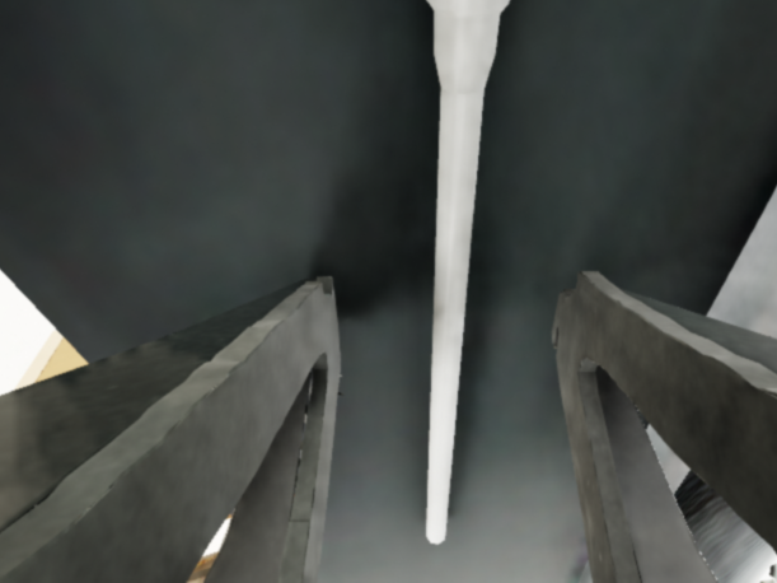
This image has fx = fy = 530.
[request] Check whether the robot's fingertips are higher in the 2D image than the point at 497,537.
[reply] Yes.
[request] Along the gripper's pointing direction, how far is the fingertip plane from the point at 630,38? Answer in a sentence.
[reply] The axial distance from the jaws to the point at 630,38 is 0.7 cm.
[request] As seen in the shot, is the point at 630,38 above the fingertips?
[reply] Yes.
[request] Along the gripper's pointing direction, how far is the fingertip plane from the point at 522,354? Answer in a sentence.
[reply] The axial distance from the jaws to the point at 522,354 is 0.9 cm.
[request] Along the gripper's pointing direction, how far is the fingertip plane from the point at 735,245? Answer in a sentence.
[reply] The axial distance from the jaws to the point at 735,245 is 1.2 cm.
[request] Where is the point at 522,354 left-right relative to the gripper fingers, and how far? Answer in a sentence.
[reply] I need to move sideways to line up with the point at 522,354, and the move is 1.4 cm right.
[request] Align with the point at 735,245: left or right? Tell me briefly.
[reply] Measured against the claw, the point at 735,245 lies right.
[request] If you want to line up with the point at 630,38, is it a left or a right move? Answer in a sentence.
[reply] With respect to the fingers, the point at 630,38 is located on the right.
